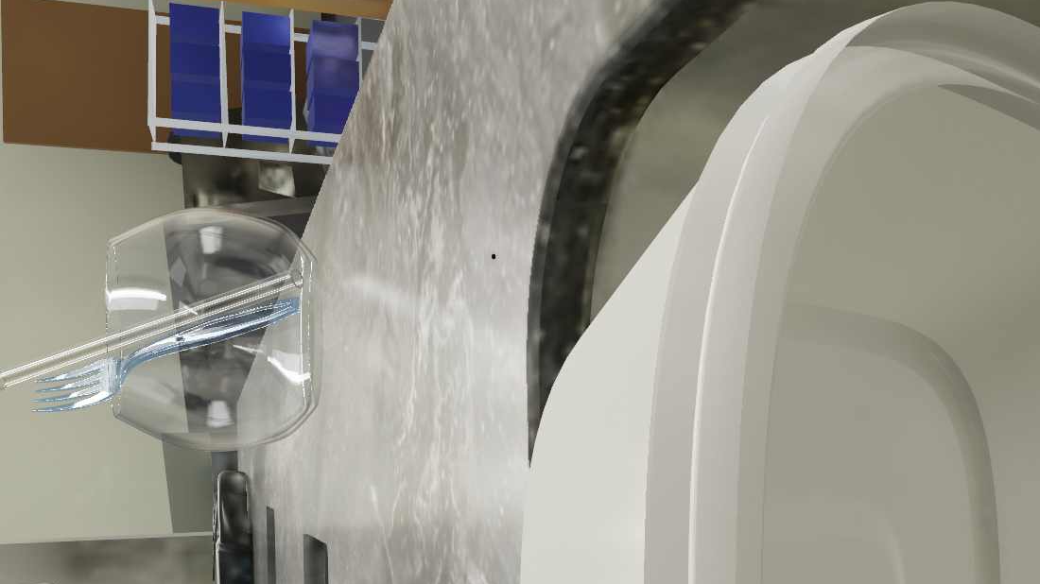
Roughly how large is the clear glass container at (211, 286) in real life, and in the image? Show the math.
True span ≈ 12.0 cm
Edge pixels: (214, 206), (214, 451)
Span in the image = 451 - 206 = 245 px
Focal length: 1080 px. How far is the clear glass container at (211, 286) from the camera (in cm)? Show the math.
Depth = focal length · true span / span in the image = 1080 · 12.0 / 245 = 52.9 cm
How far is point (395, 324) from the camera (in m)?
0.336
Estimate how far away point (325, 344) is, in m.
0.530
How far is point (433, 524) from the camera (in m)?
0.285
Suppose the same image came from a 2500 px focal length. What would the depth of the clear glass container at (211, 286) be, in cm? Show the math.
Depth = focal length · true span / span in the image = 2500 · 12.0 / 245 = 122.4 cm
